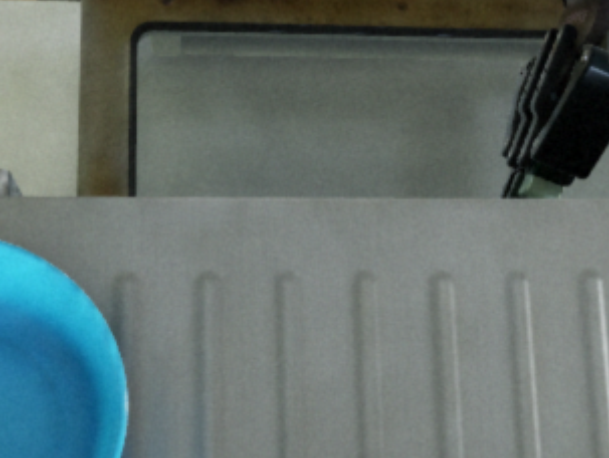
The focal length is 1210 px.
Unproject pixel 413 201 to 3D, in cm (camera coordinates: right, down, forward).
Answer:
(4.1, -1.0, 46.0)

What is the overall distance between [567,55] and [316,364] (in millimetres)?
208

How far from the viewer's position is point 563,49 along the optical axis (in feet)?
1.803

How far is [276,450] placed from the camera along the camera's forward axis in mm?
428

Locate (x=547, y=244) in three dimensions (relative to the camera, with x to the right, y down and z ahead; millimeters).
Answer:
(93, 6, 458)

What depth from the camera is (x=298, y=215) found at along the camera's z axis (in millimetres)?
456

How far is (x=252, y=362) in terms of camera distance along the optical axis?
43.8 centimetres

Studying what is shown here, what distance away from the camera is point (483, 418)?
436 millimetres

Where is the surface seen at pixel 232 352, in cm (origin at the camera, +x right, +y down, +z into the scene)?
(-2.6, 4.4, 43.8)

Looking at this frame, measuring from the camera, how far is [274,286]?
0.447 m

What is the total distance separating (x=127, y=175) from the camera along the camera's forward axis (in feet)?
2.133

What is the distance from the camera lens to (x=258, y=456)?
427mm

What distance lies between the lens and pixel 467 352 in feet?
1.454

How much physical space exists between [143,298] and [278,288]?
0.048 m
